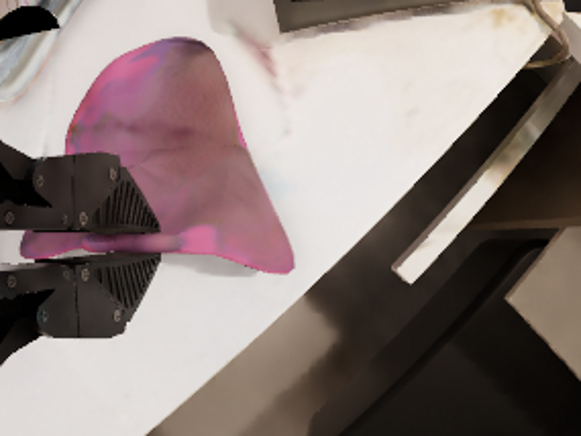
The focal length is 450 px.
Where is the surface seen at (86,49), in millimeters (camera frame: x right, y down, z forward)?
(-144, -117, 280)

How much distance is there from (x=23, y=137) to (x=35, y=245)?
3.97 inches

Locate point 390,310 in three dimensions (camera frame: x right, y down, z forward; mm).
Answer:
(223, 209, 984)

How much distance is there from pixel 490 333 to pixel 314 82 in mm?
572

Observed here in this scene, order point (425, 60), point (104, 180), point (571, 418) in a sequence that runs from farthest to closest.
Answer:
point (571, 418) > point (425, 60) > point (104, 180)

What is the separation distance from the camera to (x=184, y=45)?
0.269 meters

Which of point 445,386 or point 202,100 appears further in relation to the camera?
point 445,386

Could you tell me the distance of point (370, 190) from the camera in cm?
26.2

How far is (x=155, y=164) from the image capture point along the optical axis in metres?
0.256

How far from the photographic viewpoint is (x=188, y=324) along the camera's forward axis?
0.877 ft

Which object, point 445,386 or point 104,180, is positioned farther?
point 445,386

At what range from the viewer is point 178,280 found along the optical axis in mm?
269

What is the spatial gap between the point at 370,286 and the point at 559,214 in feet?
1.741

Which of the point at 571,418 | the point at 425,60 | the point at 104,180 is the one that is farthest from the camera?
the point at 571,418

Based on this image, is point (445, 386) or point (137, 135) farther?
point (445, 386)

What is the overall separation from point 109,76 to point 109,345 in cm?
17.7

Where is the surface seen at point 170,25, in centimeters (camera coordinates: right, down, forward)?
(-8.1, -12.8, 27.5)

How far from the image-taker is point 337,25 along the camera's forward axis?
266mm

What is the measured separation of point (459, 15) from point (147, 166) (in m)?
0.220

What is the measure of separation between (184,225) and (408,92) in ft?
0.506

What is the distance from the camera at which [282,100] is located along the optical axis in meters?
0.267

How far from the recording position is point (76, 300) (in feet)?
0.429

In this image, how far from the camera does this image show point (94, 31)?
280 mm
